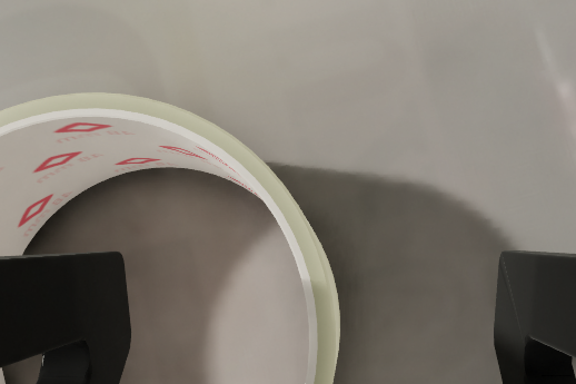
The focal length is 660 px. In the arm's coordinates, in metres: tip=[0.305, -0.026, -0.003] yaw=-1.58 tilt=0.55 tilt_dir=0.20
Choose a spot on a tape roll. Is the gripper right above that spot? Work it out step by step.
Tape roll: at (38, 157)
Where the gripper would land: (328, 303)
Gap right in the image ≈ -0.059 m
Gap up in the image ≈ 0.028 m
Image right, in the arm's axes = (cos(yaw), sin(yaw)) = (cos(-1.58), sin(-1.58)) = (-0.009, -1.000)
Image up, in the arm's axes = (-sin(yaw), cos(yaw)) = (1.000, -0.009)
Move = gap right × image right + gap up × image up = -0.059 × (-0.009, -1.000) + 0.028 × (1.000, -0.009) = (0.029, 0.059) m
Target = tip + move = (0.305, -0.026) + (0.029, 0.059) = (0.334, 0.033) m
Distance to move = √(0.029² + 0.059²) = 0.066 m
Lined up (within 0.02 m)? 0.066 ≥ 0.02, so no
